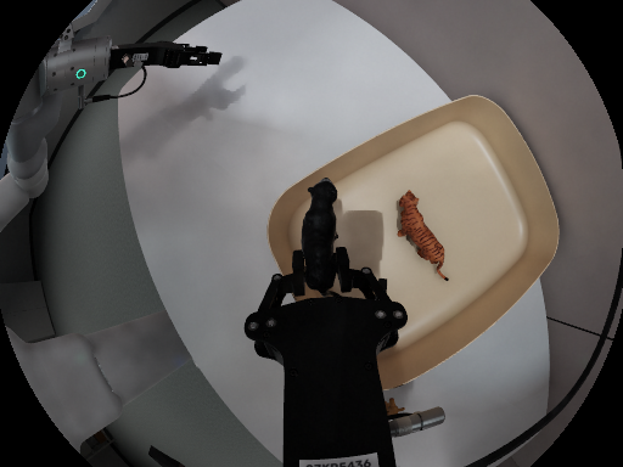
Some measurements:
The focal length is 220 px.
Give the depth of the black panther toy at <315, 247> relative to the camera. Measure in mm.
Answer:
approx. 152 millimeters
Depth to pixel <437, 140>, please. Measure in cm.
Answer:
approx. 26.4 centimeters
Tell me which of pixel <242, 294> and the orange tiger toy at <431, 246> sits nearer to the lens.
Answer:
the orange tiger toy at <431, 246>
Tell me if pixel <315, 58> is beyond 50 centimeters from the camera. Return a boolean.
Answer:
false
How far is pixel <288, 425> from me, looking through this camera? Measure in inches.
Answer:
approx. 2.6 inches
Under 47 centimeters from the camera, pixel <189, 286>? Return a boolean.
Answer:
true
